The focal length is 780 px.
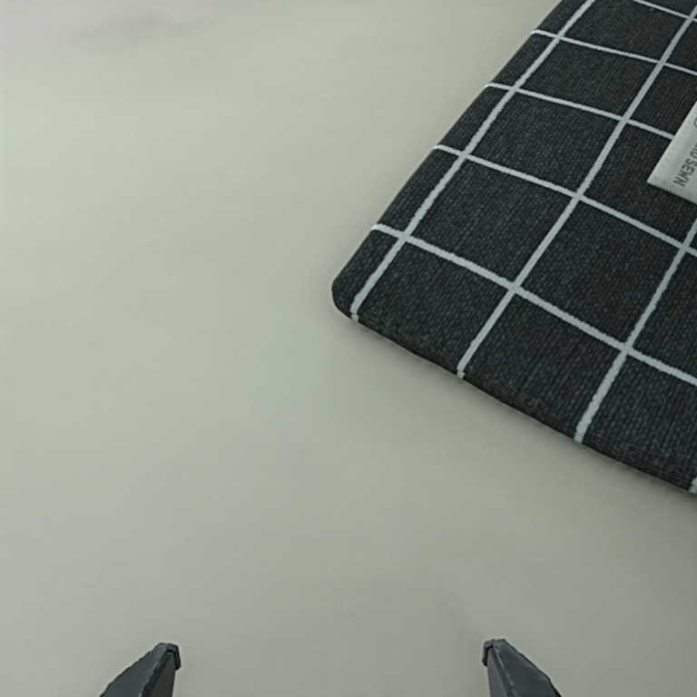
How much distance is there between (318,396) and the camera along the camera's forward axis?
217 millimetres

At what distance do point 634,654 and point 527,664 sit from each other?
6.4cm

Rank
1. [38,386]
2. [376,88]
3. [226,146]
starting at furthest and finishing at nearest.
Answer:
[376,88] → [226,146] → [38,386]

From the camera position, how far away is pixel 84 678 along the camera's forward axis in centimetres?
17.2

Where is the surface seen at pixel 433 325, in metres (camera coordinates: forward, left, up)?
(0.218, -0.024, 0.007)

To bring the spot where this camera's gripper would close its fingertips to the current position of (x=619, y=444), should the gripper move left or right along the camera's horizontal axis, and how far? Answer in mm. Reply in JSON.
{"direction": "right", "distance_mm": 70}

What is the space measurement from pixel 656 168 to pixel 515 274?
0.062m

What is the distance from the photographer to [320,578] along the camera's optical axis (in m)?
0.186

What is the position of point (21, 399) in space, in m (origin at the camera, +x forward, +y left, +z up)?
(0.216, 0.091, -0.014)

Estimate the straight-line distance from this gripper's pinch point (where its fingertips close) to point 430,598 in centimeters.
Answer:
5.1

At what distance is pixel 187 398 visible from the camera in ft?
0.710

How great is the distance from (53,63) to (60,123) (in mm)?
41

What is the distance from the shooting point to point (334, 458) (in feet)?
0.673

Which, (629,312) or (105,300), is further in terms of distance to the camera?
(105,300)

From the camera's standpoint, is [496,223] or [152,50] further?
[152,50]

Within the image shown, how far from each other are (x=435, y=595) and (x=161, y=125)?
20.0 cm

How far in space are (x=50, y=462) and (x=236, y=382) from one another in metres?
0.053

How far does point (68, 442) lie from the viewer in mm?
208

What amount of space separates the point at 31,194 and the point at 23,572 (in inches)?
5.42

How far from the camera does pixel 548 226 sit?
0.231 metres

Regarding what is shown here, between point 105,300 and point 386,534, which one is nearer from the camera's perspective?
point 386,534

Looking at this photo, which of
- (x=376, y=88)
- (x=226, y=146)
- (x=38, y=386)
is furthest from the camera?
(x=376, y=88)

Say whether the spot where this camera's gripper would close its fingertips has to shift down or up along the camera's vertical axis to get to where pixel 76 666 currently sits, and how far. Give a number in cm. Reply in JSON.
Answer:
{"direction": "down", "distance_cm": 1.9}

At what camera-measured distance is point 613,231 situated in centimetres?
23.0

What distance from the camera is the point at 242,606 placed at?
182mm

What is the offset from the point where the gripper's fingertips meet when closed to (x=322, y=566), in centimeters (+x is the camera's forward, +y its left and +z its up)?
(5.1, 0.5, -0.1)

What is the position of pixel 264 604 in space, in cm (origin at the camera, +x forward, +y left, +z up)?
(18.2, 2.0, -6.0)
